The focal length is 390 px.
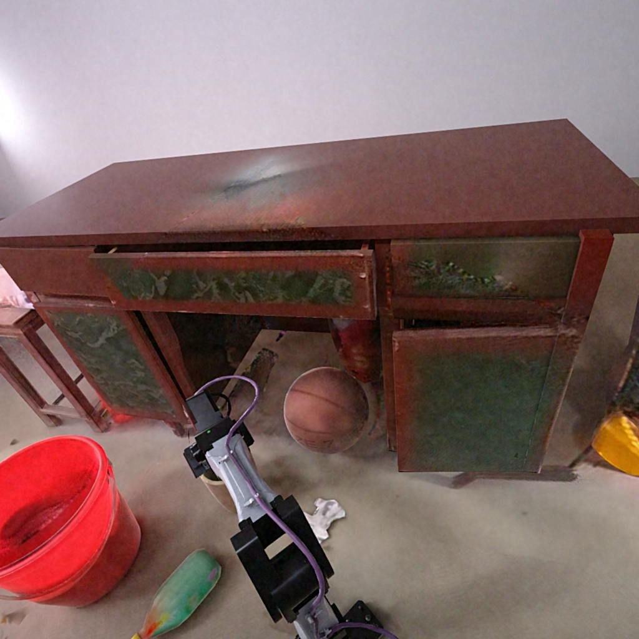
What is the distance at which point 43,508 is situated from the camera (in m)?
0.942

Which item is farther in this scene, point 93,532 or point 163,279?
point 93,532

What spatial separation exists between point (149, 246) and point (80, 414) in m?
0.723

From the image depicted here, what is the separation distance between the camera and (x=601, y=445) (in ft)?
2.873

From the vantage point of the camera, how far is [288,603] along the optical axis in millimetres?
474

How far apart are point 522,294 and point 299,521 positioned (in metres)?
0.435

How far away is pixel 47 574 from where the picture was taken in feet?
2.447

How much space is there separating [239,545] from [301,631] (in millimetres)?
275

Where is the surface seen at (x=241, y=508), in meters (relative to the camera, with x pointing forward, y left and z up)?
(0.513, 0.103, -0.249)

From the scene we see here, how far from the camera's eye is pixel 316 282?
1.959ft

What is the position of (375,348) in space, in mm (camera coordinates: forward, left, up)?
(1187, -171, -89)

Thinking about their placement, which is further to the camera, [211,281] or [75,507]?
[75,507]

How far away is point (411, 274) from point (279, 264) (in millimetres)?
201

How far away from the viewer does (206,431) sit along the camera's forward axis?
0.661 meters

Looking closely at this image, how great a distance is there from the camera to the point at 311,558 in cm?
45.1

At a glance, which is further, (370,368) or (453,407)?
(370,368)

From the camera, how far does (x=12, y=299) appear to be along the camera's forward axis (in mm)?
1028
